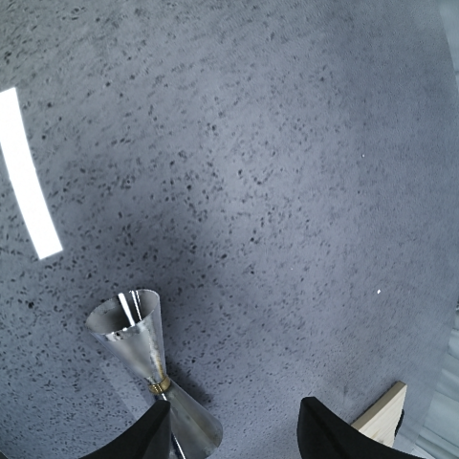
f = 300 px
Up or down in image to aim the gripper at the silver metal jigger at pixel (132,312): Up
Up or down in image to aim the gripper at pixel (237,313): Up
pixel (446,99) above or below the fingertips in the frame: Above
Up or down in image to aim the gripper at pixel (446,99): Up
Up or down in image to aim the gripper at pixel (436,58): Up
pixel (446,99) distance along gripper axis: 19.4 centimetres
